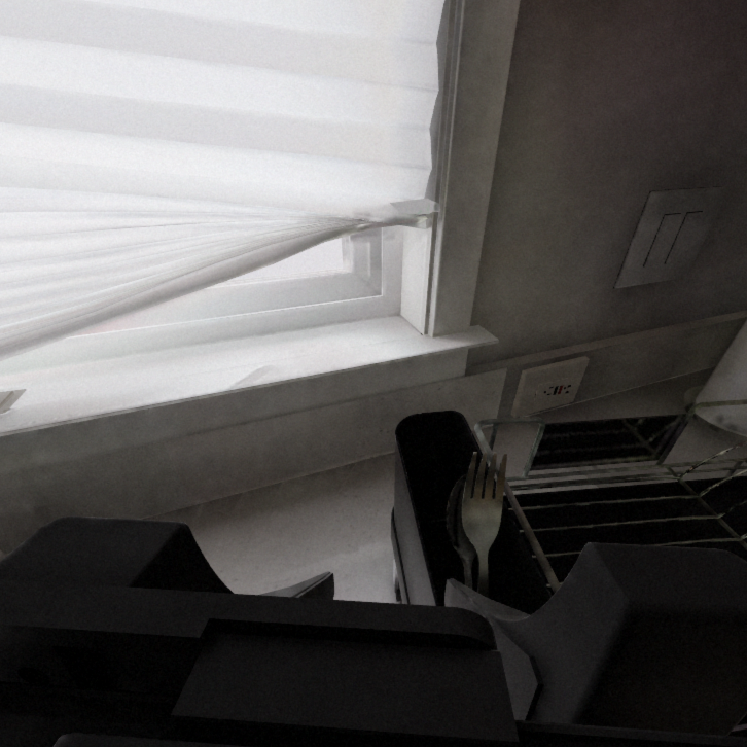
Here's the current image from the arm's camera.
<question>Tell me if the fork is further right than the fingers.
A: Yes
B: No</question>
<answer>A</answer>
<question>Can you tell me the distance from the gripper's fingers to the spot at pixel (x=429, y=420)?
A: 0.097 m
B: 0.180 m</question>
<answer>B</answer>
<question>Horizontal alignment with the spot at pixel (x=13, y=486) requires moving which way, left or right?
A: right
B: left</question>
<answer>B</answer>
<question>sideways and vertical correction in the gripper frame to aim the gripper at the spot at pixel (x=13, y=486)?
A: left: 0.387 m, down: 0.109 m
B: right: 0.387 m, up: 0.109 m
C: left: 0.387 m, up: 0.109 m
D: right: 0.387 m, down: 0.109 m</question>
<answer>A</answer>
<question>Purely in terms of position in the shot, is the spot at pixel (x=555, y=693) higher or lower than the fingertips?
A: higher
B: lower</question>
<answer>B</answer>
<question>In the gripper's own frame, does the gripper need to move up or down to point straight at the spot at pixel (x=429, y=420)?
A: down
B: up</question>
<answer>A</answer>
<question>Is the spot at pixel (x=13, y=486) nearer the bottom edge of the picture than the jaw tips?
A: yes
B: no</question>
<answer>B</answer>
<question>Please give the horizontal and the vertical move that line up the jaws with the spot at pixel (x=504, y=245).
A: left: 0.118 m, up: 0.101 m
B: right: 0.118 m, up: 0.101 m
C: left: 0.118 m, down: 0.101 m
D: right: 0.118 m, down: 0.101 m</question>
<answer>B</answer>
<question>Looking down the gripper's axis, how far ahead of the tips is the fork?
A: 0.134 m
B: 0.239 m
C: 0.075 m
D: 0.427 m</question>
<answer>C</answer>
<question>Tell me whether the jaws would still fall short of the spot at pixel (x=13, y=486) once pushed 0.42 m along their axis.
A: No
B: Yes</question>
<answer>A</answer>
